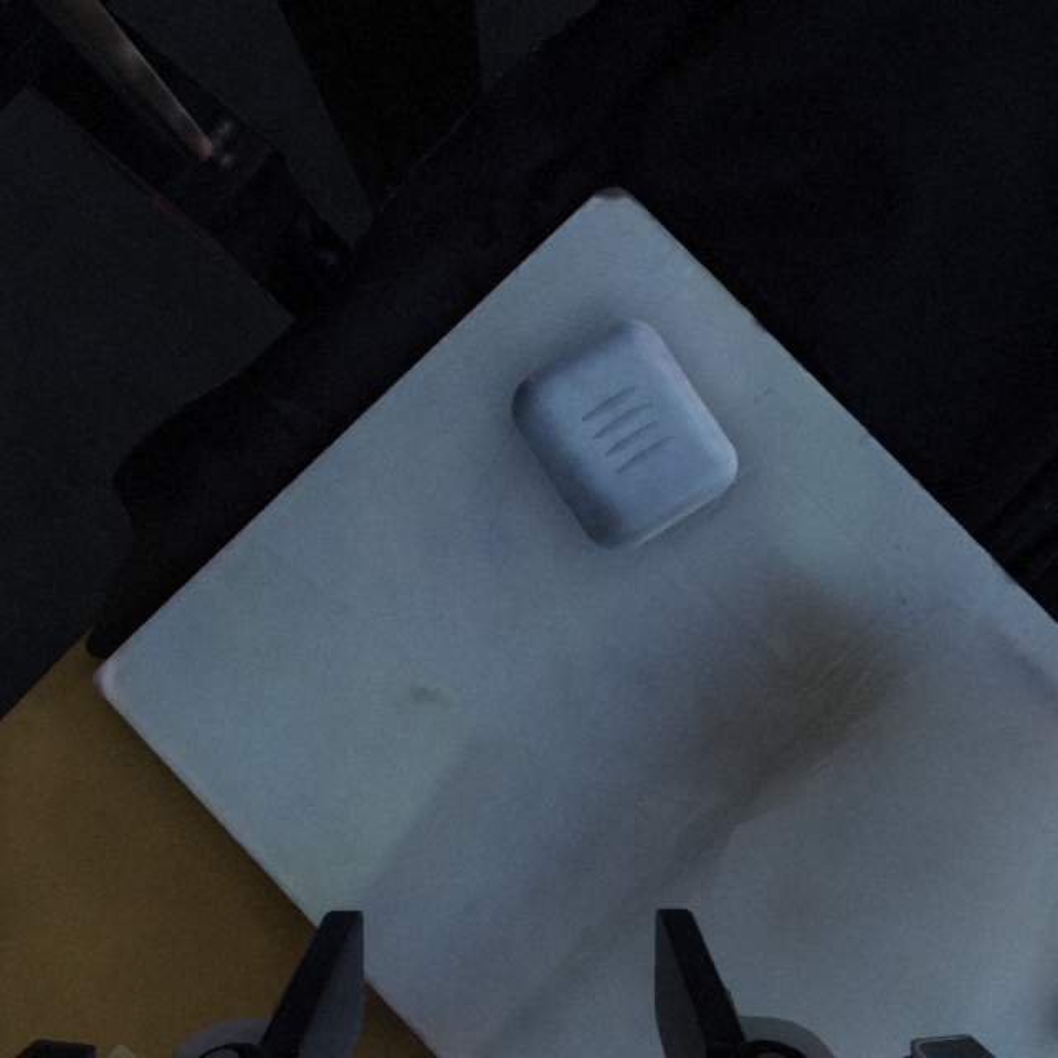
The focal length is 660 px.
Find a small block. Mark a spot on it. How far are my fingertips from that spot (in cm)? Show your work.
Where the fingertips would meet: at (510, 945), depth ~ 12.9 cm
Small block: at (667, 440), depth ~ 15.9 cm
Forward = object depth - fingertip depth = 15.9 - 12.9 = 3.0 cm
Right of the fingertips ~ 3.7 cm
Down from the fingertips ~ -10.3 cm
Straight-line distance = sqrt(forward**2 + right**2 + down**2) = sqrt(3.0**2 + 3.7**2 + (-10.3)**2) = 11.3 cm
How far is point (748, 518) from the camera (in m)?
0.18
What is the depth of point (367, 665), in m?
0.18
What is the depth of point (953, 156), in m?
0.18
